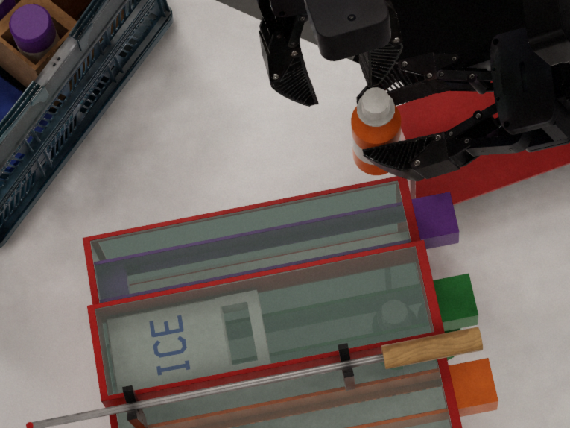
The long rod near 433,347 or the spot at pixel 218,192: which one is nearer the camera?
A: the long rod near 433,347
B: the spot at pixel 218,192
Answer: A
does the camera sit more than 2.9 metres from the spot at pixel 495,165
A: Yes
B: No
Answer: B
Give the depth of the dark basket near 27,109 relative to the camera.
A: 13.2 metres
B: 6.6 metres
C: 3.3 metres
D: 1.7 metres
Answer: D
